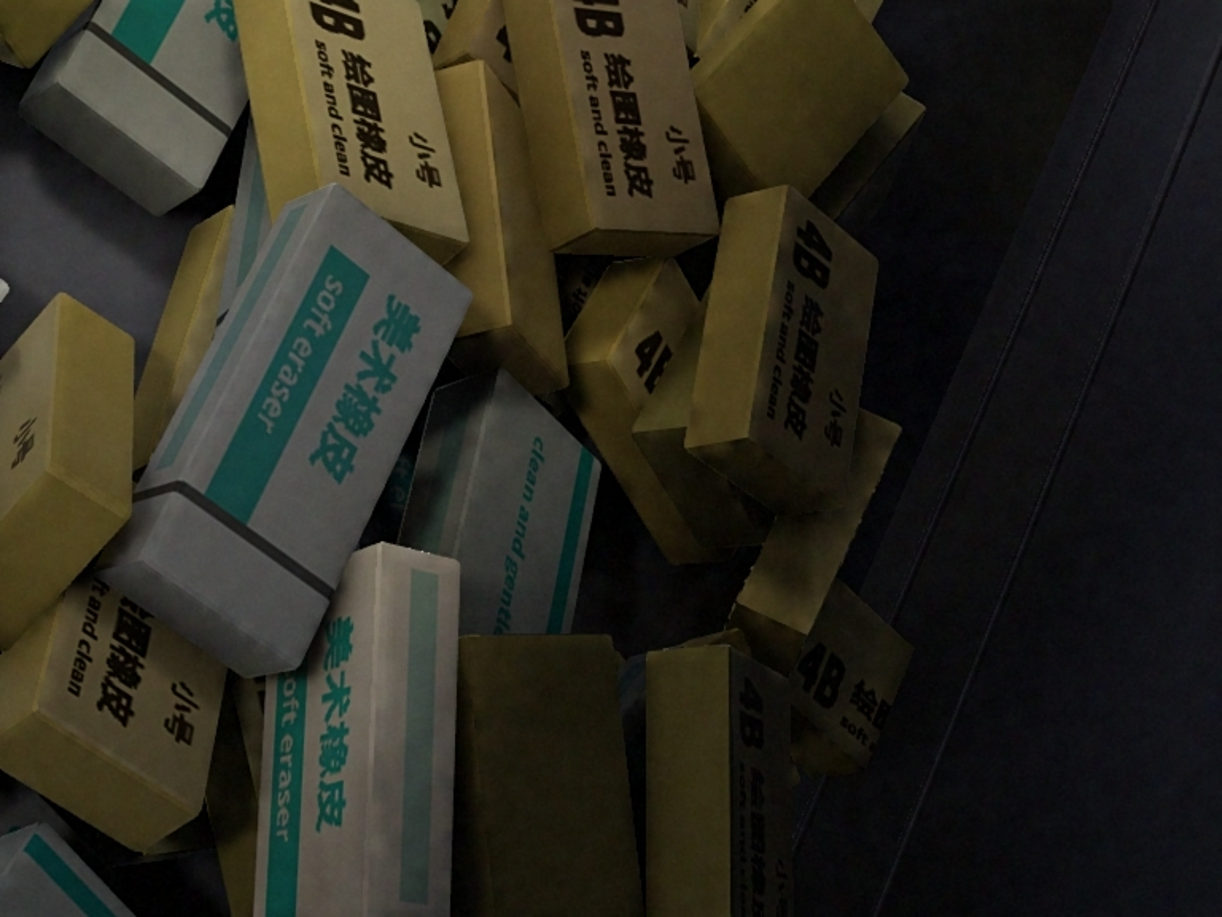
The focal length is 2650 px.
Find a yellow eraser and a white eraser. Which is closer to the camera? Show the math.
Yellow eraser: at (759, 397), depth ≈ 33.0 cm
White eraser: at (306, 475), depth ≈ 28.6 cm
Comparison: 28.6 < 33.0
Closer to the camera: white eraser
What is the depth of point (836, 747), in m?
0.36
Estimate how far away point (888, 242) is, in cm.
41.2
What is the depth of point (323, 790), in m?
0.28
